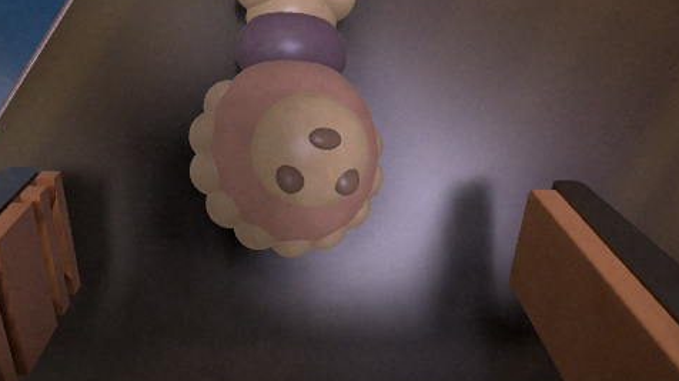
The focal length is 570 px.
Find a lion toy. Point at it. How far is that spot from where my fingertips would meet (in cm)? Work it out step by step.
Where the fingertips would meet: at (300, 231), depth ≈ 7.3 cm
Lion toy: at (281, 149), depth ≈ 7.2 cm
Ahead = object depth − fingertip depth = 7.2 − 7.3 = -0.1 cm
Right of the fingertips ≈ -0.2 cm
Down from the fingertips ≈ -1.0 cm
Distance = √(ahead² + right² + down²) = √((-0.1)² + (-0.2)² + (-1.0)²) = 1.0 cm
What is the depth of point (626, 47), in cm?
9.8
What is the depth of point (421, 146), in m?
0.10
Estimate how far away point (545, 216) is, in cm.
6.6
